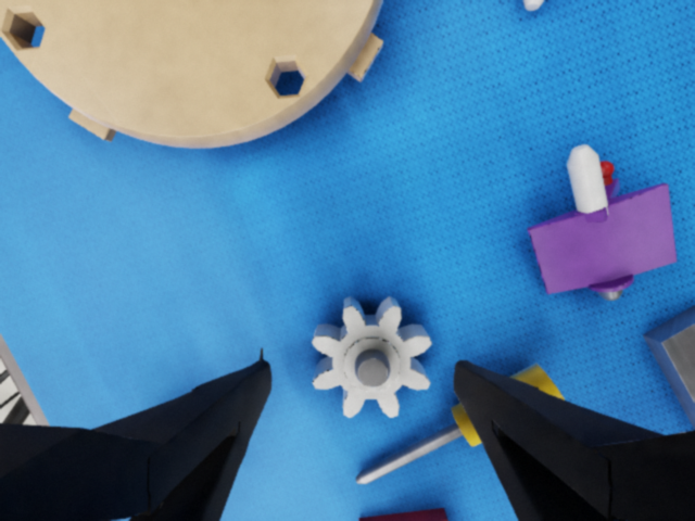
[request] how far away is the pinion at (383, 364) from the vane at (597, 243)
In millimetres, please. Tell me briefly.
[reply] Roughly 81 millimetres.
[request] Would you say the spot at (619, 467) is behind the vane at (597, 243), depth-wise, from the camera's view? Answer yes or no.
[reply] No.
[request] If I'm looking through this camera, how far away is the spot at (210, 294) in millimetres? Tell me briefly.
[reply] Roughly 123 millimetres.
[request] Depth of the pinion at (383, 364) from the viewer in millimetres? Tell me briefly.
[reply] 105 millimetres from the camera.
